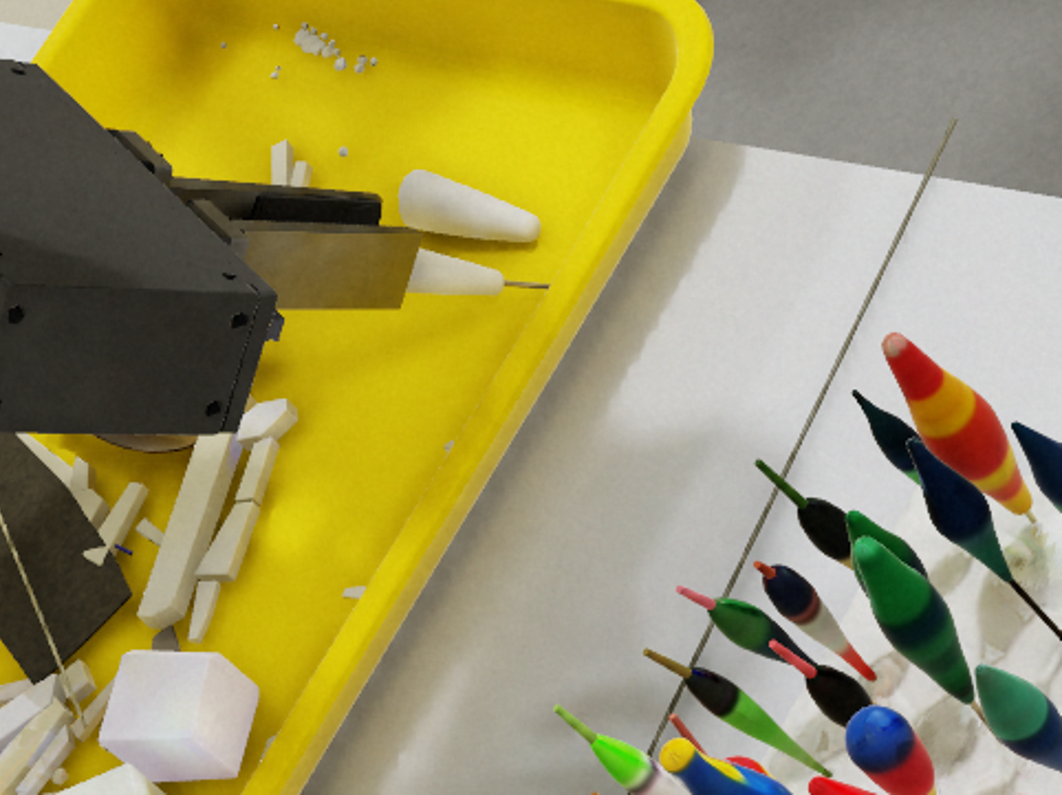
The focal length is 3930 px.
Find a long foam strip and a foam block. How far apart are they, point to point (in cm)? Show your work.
Long foam strip: pixel (190, 536), depth ≈ 120.6 cm
Foam block: pixel (150, 716), depth ≈ 114.4 cm
Offset across the image ≈ 4.9 cm
Depth offset = 120.6 - 114.4 = 6.2 cm
Total distance = sqrt(offset across the image^2 + depth offset^2) = sqrt(4.9^2 + 6.2^2) = 7.9 cm
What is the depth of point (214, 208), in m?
1.113
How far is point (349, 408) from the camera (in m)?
1.214
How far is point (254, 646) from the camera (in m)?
1.177
